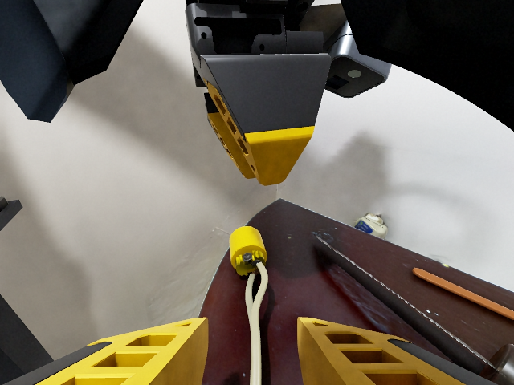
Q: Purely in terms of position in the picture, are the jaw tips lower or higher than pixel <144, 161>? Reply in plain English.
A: The jaw tips are lower in the picture.
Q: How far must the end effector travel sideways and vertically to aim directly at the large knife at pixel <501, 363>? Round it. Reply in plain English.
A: I'd say 12 cm to the right and 2 cm down.
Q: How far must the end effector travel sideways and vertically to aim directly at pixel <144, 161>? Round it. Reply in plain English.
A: I'd say 25 cm to the left and 12 cm up.
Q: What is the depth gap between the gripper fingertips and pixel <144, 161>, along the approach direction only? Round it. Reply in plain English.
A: Pixel <144, 161> is 35 cm ahead.
